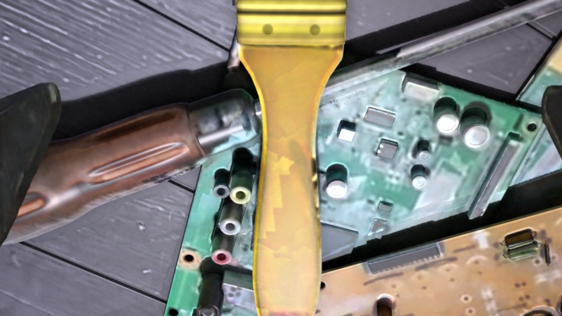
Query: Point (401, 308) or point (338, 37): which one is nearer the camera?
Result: point (338, 37)
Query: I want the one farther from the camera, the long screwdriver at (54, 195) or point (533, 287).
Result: point (533, 287)
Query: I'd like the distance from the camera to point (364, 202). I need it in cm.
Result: 24.8
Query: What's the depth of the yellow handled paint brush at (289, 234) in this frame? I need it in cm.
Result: 22.5
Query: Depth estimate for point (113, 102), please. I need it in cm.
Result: 23.3
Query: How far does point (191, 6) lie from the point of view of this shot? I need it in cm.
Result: 21.4
